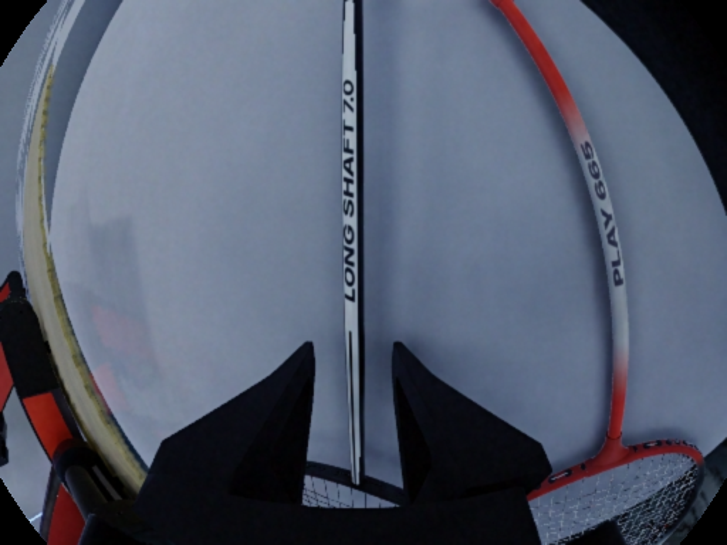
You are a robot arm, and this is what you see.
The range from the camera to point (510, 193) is 9.5 cm.
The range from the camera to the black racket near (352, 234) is 9.0 cm.
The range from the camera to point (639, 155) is 7.0 cm.
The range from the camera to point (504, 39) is 8.0 cm.
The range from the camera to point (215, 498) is 3.2 cm.
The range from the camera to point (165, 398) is 22.6 cm.
